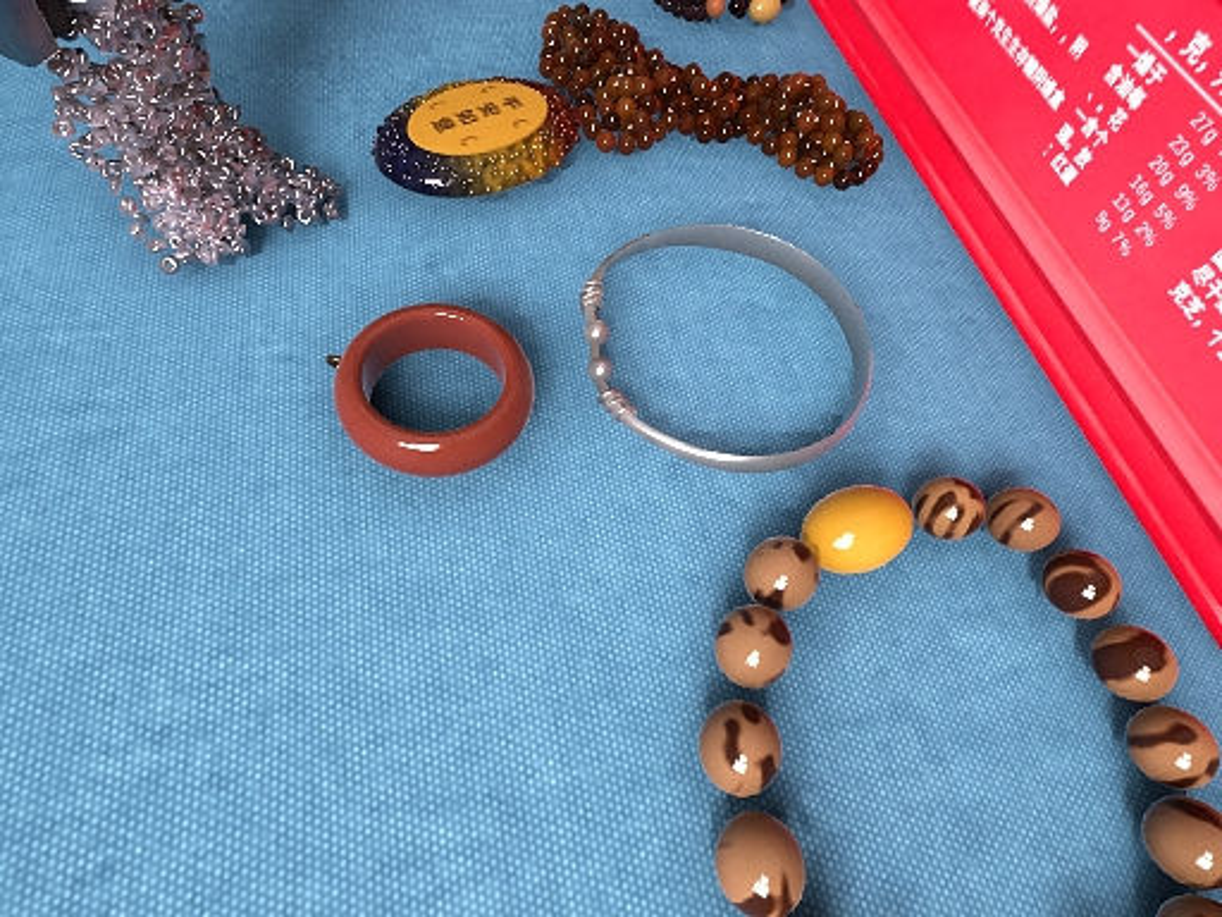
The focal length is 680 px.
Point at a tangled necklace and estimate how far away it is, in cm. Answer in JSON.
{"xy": [168, 151], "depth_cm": 10.1}
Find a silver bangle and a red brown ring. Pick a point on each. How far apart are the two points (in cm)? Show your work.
Silver bangle: pixel (819, 278), depth ≈ 12.5 cm
Red brown ring: pixel (483, 440), depth ≈ 9.4 cm
Gap across the image ≈ 6.4 cm
Depth gap = 12.5 - 9.4 = 3.1 cm
Distance = sqrt(gap across the image^2 + depth gap^2) = sqrt(6.4^2 + 3.1^2) = 7.1 cm
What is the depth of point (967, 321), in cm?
13.1
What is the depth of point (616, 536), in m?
0.10
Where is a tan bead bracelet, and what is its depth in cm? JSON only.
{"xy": [745, 643], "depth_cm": 8.4}
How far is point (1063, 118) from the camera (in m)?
0.12
